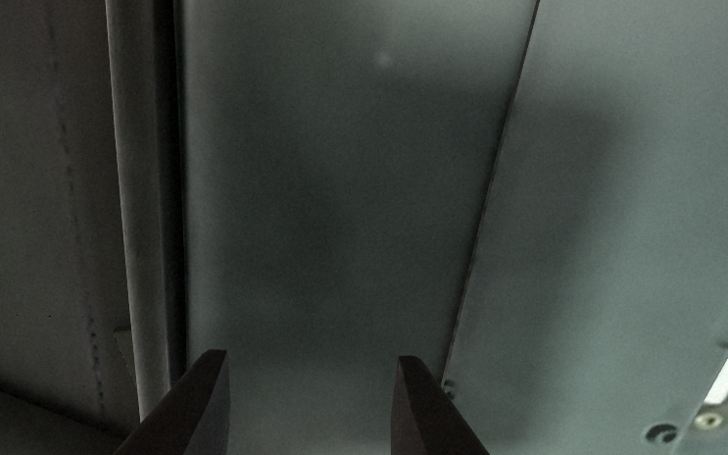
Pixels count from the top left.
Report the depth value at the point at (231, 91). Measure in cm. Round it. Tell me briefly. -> The camera sees the point at (231, 91) at a depth of 10 cm.
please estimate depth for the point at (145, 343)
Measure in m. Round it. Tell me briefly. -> The z-distance from the camera to the point at (145, 343) is 0.13 m.
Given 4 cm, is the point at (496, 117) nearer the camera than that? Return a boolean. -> false
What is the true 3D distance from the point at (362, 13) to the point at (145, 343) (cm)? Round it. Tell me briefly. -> A string stretched from the point at (362, 13) to the point at (145, 343) would measure 7 cm.
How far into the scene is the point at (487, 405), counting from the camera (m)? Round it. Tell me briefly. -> The camera sees the point at (487, 405) at a depth of 0.14 m.
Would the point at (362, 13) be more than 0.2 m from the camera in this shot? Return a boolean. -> false
